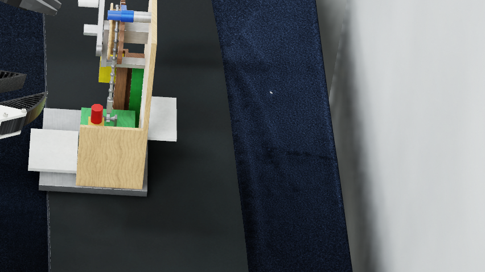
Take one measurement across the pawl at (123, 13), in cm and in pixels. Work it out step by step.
Real size ≈ 3.8 cm
Endpoints: (107, 12), (133, 14)
Apparent size = √((133 - 107)² + (14 - 12)²) = 26 px
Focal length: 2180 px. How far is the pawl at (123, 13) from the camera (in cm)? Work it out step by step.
Distance from the camera = focal length · real size / apparent size = 2180 · 3.8 / 26 = 318.6 cm
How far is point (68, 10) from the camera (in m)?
3.686
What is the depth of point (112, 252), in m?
3.256
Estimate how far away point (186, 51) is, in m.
3.631
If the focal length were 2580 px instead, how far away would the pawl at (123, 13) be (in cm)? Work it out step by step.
Distance from the camera = focal length · real size / apparent size = 2580 · 3.8 / 26 = 377.1 cm
